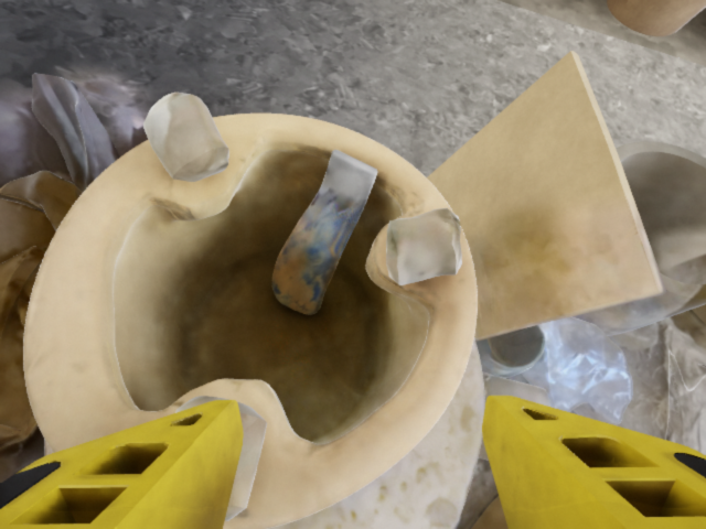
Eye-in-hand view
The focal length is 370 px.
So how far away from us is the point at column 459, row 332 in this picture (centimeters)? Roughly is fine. 23 cm
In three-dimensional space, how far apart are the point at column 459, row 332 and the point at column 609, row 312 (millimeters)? 467 mm
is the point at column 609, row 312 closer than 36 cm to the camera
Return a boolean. false
